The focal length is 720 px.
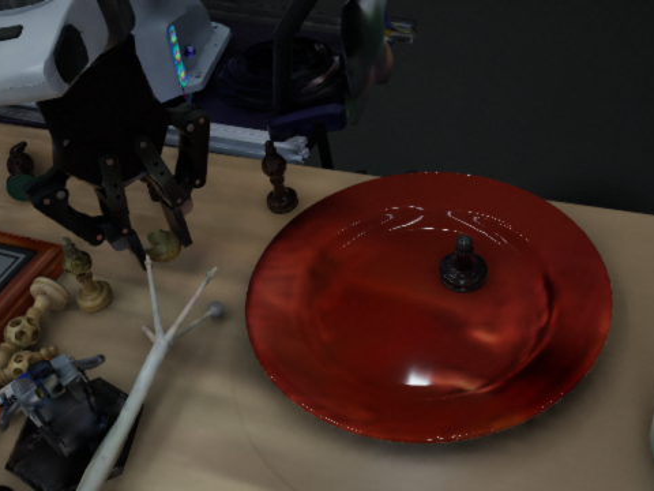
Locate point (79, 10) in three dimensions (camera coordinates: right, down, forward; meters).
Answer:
(-0.135, -0.128, 0.397)

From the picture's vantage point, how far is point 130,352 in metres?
0.541

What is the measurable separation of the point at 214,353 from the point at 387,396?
137mm

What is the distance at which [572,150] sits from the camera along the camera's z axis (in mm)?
2123

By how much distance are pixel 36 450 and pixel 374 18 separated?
24.36 inches

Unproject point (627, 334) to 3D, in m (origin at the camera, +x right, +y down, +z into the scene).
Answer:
(0.205, 0.061, 0.492)

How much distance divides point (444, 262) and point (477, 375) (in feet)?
0.317

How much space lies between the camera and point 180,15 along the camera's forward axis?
0.933 meters

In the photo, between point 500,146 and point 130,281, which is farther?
point 500,146

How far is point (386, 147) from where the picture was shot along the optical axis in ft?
7.413

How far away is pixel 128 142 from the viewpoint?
492 millimetres

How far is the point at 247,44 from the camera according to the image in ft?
3.476

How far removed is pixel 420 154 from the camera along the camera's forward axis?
2212 millimetres

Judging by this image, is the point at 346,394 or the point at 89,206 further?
the point at 89,206

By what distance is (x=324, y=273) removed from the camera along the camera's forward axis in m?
0.568

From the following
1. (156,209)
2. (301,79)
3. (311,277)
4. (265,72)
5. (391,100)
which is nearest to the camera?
(311,277)

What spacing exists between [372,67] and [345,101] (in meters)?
0.070
